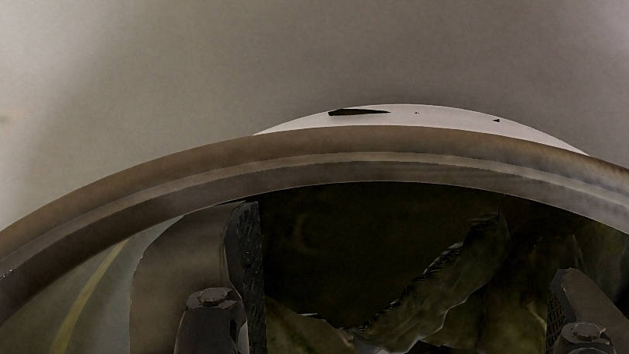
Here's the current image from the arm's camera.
Q: need to line the fingers up with point (x=309, y=92), which way, left or right? Answer in a sentence.
A: For point (x=309, y=92), it's left.
Q: Robot, how far are your fingertips from point (x=111, y=8)? Tell me briefly.
A: 13.4 cm from the fingertips.
Q: If you want to line up with point (x=480, y=303), is it a left or a right move? Tell me briefly.
A: Right, as far as I can tell.
Q: Depth of point (x=309, y=92) from the viewer? Answer in a sentence.
A: The camera is 26.5 cm from point (x=309, y=92).
